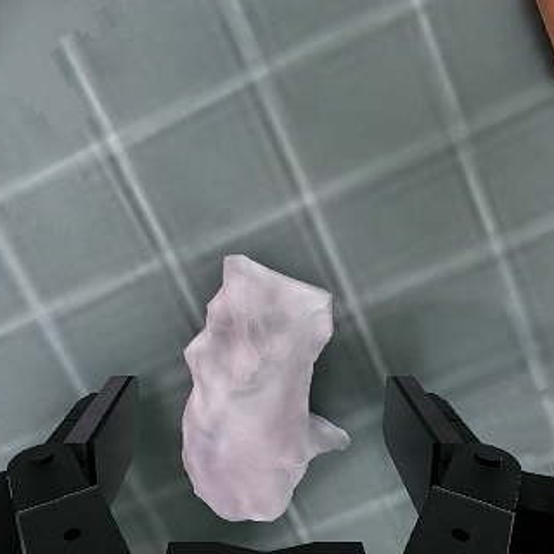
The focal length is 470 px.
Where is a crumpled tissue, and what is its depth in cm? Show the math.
Position in the image: (257, 475)
Opposite edges: (266, 266), (266, 521)
Size in the image = 521 − 266 = 255 px
Real size ≈ 7.6 cm
Depth = focal length × real size ÷ size in the image = 470 × 7.6 ÷ 255 = 14.0 cm
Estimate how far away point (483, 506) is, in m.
0.07
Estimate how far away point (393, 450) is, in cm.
13.0
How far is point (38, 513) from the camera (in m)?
0.07
